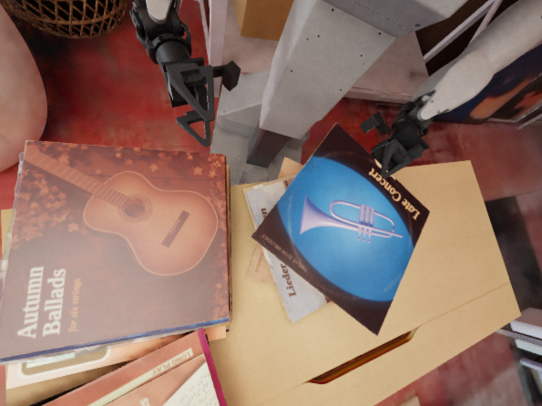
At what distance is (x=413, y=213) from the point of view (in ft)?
1.497

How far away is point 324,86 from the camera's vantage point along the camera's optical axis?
502mm

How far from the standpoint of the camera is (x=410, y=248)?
1.426 ft

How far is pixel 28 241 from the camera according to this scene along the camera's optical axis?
28.2cm

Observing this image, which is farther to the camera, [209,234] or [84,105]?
[84,105]

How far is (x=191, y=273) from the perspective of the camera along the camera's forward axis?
0.342 metres

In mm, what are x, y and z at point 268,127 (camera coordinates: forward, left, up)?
(686, 11, 260)

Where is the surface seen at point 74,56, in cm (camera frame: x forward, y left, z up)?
(109.1, 110.3, 81.5)

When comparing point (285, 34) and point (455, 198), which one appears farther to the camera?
point (455, 198)

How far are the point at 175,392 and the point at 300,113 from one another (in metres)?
0.691

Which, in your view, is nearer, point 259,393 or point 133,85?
point 259,393

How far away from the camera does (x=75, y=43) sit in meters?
1.107

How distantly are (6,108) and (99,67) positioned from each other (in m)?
0.639

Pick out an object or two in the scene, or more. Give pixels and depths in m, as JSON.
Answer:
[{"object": "brown guitar album", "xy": [91, 274], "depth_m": 0.297}]

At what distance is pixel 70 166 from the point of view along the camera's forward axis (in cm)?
31.8

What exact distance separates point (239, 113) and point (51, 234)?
79.0cm

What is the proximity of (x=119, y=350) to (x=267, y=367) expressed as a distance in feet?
0.916

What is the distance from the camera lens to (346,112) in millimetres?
1667
